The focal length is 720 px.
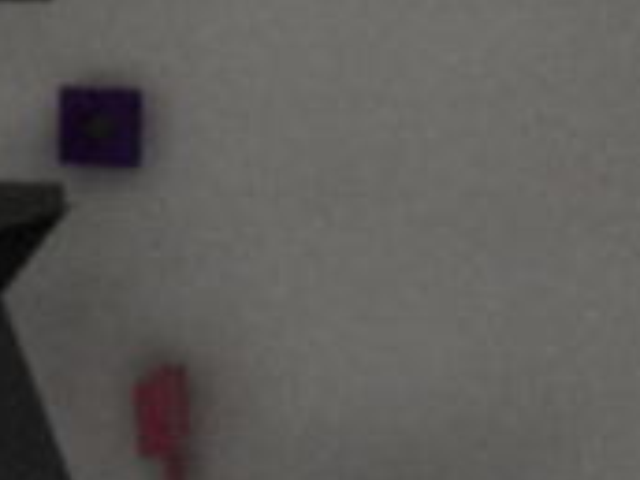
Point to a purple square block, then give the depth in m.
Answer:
(124, 143), 0.205 m

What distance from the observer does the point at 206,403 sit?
216mm

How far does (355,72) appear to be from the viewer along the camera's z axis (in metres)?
0.201

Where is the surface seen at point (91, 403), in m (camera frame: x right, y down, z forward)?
(-0.066, 0.047, 0.220)

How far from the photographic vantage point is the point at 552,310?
0.203 metres

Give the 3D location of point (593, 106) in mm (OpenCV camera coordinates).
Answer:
(77, -38, 195)

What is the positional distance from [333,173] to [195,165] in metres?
0.040

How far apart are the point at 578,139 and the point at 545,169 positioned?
0.012m

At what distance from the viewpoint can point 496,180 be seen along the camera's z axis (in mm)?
200

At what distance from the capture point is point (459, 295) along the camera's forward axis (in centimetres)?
20.5

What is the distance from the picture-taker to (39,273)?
0.714 feet

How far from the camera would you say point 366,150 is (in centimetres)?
20.3

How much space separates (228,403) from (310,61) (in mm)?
101

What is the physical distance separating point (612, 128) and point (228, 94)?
0.108 meters

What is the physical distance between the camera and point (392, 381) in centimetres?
21.0

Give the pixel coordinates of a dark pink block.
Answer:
(158, 396)
